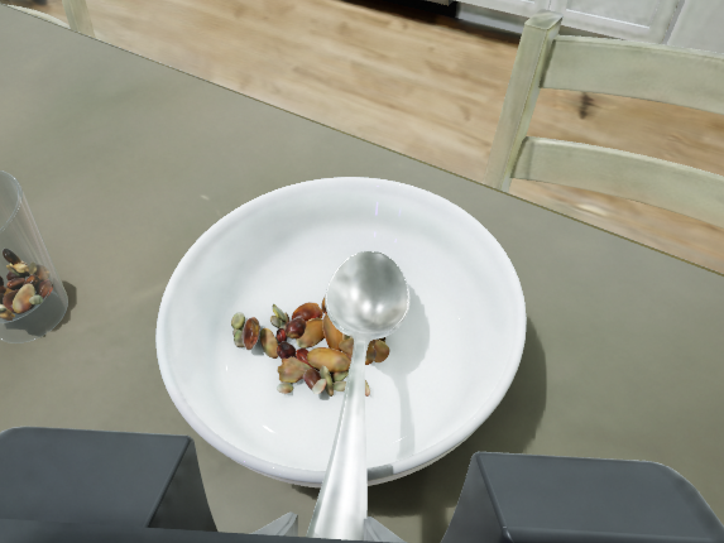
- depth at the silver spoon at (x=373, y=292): 10.6 inches.
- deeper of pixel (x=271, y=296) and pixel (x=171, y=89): Pixel (x=171, y=89).
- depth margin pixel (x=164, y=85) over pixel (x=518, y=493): 17.8 inches.
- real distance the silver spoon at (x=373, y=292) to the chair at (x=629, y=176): 15.4 inches.
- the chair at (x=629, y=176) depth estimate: 21.6 inches.
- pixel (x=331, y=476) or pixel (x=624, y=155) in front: Pixel (x=331, y=476).
